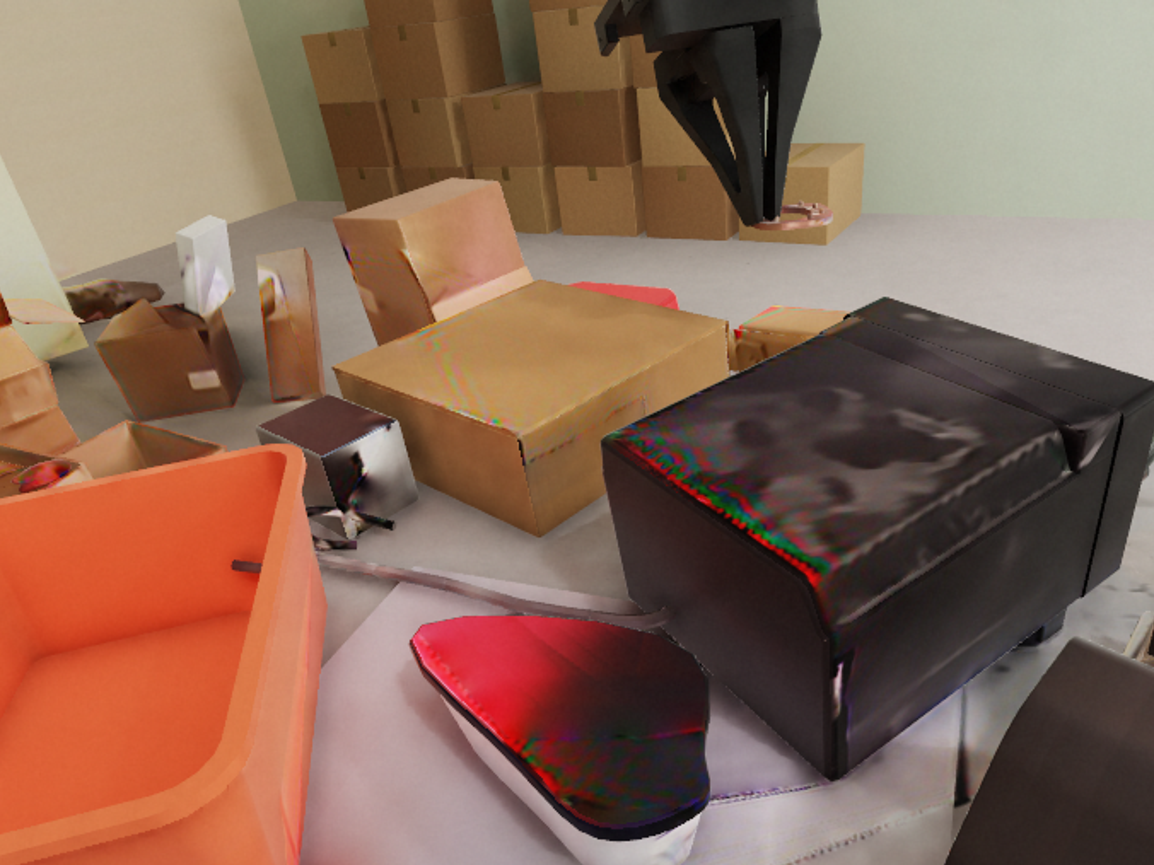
From the image, the width of the black soldering station at (938,522) is estimated at 6.6 inches.
From where the picture was taken, the black soldering station at (938,522) is about 9.0 inches away.
